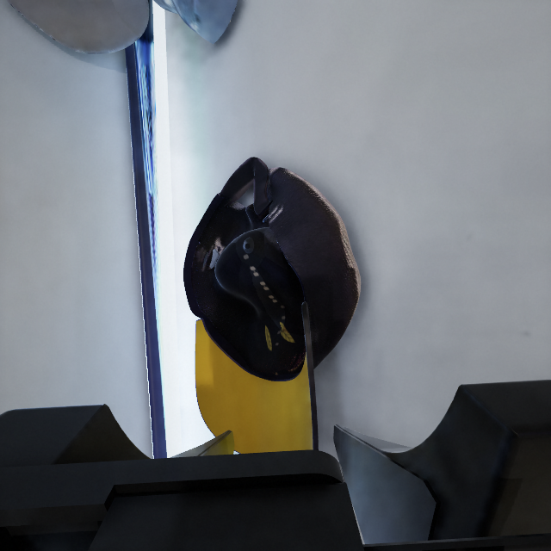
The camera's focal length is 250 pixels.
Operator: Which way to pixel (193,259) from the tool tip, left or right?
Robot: Left for pixel (193,259).
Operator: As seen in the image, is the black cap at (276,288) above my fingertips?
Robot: Yes.
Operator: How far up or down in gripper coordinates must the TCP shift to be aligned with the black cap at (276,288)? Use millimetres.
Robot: Shift 52 millimetres up.
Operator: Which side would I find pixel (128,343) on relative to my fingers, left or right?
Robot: Left, I think.
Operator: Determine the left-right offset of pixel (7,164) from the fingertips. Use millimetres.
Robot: Around 288 millimetres to the left.
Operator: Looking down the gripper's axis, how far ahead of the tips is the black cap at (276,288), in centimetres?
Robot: 9.0 centimetres or so.
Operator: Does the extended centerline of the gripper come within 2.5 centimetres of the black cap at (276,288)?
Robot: No.
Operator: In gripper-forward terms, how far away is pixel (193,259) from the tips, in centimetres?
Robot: Approx. 17.5 centimetres.
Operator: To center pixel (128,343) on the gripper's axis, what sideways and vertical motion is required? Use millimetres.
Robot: Go 188 millimetres to the left and 55 millimetres down.
